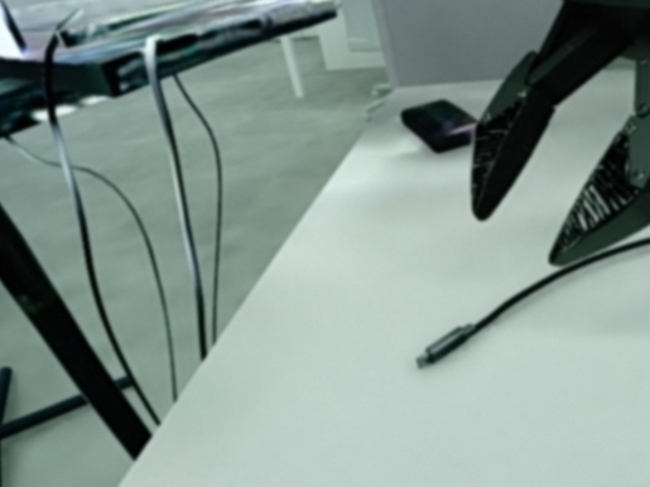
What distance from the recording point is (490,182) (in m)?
0.27

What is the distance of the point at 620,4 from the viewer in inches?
8.23

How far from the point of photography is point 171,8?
0.43 meters

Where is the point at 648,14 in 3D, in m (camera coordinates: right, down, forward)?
(0.148, -0.107, 0.201)

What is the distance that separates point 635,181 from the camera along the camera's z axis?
0.638ft

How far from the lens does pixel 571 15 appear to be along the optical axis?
258 mm

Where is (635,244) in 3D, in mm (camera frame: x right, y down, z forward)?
(206, -1, 299)

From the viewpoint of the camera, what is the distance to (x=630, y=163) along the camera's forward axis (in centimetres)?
19.9

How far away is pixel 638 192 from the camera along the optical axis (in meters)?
0.19

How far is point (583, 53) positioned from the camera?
0.799 feet

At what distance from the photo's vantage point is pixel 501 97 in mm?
273
